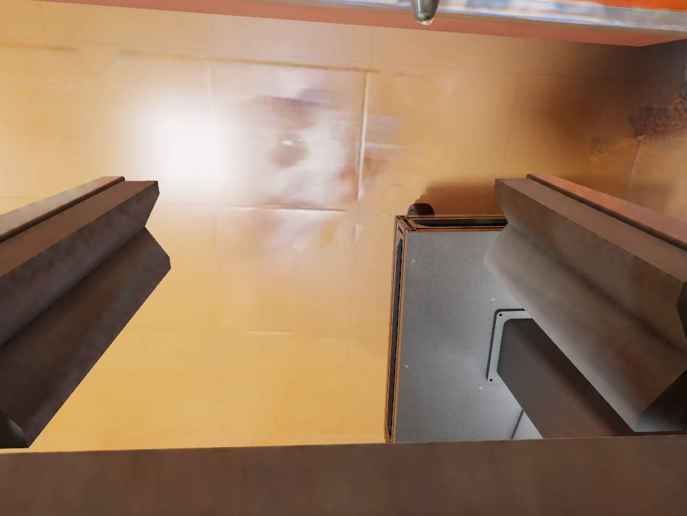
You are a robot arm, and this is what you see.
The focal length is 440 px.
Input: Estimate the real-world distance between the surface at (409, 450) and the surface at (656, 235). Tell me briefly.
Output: About 5.7 cm apart.
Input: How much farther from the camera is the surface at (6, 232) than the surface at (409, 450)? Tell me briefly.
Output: The surface at (6, 232) is farther by 3.5 cm.
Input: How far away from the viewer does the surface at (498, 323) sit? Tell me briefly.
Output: 92.3 cm or so.
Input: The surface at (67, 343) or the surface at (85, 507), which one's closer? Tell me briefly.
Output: Going with the surface at (85, 507).
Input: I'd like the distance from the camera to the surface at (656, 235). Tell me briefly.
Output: Somewhere near 6.2 cm.
